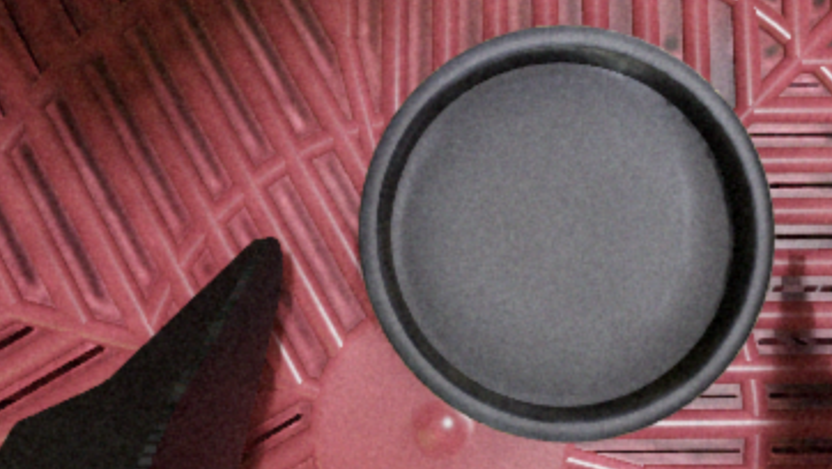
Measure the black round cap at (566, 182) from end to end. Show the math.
Actual span ≈ 5.5 cm
Endpoints: (566, 25), (566, 443)
Span in pixels = 443 - 25 = 418 px
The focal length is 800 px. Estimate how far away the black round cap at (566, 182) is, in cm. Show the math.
Distance = focal length × actual span / span in pixels = 800 × 5.5 / 418 = 10.5 cm
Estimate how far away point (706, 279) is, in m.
0.113
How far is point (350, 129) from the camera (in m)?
0.128
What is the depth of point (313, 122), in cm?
12.9
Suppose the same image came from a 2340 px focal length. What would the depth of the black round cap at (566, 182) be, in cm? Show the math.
Distance = focal length × actual span / span in pixels = 2340 × 5.5 / 418 = 30.8 cm
